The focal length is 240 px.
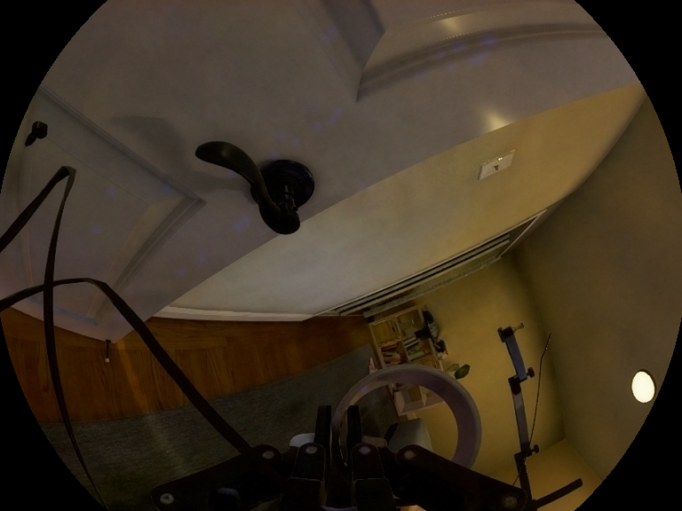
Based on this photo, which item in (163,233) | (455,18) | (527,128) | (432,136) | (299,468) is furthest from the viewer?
(527,128)

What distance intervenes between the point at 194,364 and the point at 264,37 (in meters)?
1.137

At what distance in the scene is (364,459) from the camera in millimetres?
71

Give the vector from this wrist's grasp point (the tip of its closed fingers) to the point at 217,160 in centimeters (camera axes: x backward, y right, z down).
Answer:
(-0.1, -7.3, -15.6)

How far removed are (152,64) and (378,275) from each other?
1.265m

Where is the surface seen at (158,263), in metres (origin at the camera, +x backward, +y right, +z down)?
(-0.272, -0.261, 0.011)

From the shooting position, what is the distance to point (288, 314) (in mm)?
1475

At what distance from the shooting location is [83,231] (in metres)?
0.174

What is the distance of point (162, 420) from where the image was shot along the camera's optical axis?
0.558 m

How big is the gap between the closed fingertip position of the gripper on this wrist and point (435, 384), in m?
0.064

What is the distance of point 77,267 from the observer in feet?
0.696

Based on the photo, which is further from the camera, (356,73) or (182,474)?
(182,474)

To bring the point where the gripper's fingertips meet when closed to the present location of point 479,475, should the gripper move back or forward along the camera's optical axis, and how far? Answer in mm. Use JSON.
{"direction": "back", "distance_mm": 71}

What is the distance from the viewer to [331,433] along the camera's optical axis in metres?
0.100

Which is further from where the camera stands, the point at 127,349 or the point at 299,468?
the point at 127,349

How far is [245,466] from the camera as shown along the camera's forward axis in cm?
6.2

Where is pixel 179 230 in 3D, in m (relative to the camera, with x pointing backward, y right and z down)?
(-0.236, -0.190, -0.030)

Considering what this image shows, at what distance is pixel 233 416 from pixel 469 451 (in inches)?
45.84

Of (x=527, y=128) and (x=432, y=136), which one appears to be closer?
(x=432, y=136)

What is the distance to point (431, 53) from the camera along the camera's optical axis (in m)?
0.139

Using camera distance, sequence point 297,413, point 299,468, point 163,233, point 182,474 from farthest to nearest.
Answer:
point 297,413, point 182,474, point 163,233, point 299,468

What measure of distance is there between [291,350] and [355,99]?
5.284ft

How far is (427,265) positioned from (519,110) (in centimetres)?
138.1

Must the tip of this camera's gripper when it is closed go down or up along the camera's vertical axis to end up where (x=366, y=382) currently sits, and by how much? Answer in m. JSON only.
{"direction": "up", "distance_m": 0.026}

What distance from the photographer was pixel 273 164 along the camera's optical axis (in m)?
0.197

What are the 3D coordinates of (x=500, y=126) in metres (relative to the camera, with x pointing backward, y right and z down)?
(-0.206, 0.186, -0.151)

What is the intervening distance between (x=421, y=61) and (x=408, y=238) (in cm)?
76.7
